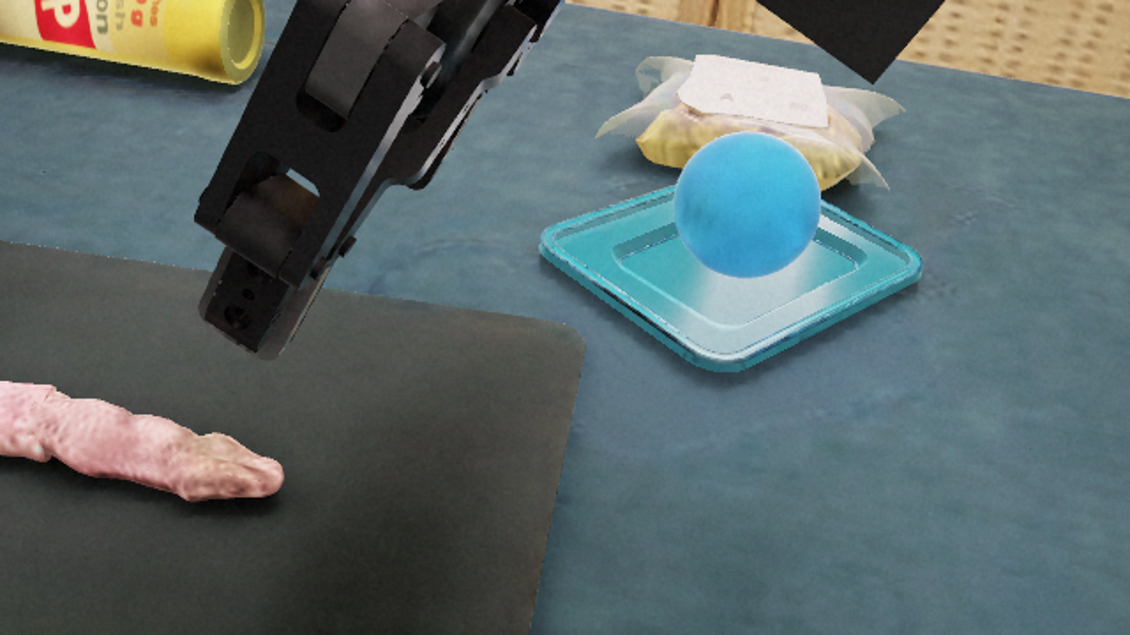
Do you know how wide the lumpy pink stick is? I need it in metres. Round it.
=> 0.02 m
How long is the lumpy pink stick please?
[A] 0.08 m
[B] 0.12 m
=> A
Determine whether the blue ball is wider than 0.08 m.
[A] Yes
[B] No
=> B
